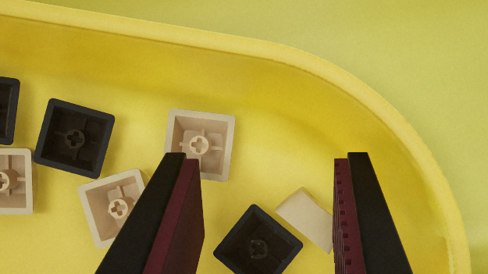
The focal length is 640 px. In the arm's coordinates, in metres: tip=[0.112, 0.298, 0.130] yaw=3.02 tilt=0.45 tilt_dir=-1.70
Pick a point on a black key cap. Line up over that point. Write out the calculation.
Black key cap: at (275, 249)
Spot straight below the gripper: (272, 193)
Gap right in the picture ≈ 0.000 m
Gap up in the picture ≈ -0.015 m
Picture right, in the arm's axes = (cos(yaw), sin(yaw)) = (cos(3.02), sin(3.02)) = (-0.993, 0.121)
Picture up, in the arm's axes = (-sin(yaw), cos(yaw)) = (-0.121, -0.993)
Move = gap right × picture right + gap up × picture up = 0.000 × (-0.993, 0.121) + (-0.015) × (-0.121, -0.993) = (0.002, 0.015) m
New position = tip + move = (0.112, 0.298) + (0.002, 0.015) = (0.114, 0.313) m
Distance to move = √(0.002² + 0.015²) = 0.015 m
Lined up before the move (within 0.02 m)? 0.015 < 0.02, so yes
